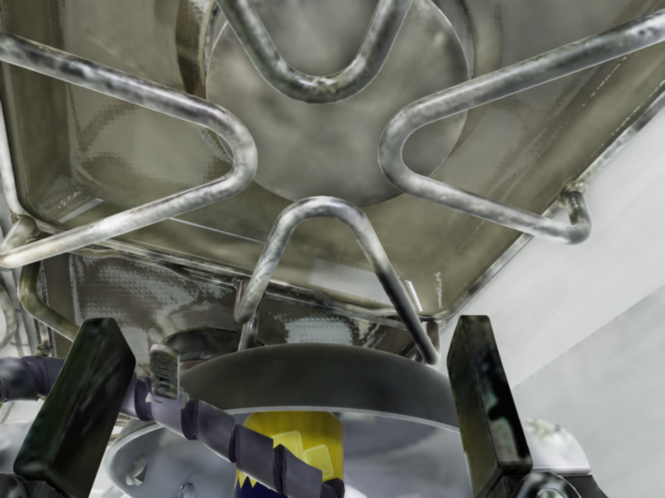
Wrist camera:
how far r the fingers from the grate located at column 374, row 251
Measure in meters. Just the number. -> 0.047
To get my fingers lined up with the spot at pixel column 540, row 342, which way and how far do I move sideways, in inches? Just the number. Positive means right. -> +4.9
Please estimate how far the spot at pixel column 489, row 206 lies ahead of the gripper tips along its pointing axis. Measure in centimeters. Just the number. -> 3.4
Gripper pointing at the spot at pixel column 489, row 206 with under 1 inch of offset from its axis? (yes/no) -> no
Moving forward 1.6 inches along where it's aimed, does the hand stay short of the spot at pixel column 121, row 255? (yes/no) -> yes
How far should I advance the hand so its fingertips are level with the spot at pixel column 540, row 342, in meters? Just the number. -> 0.060
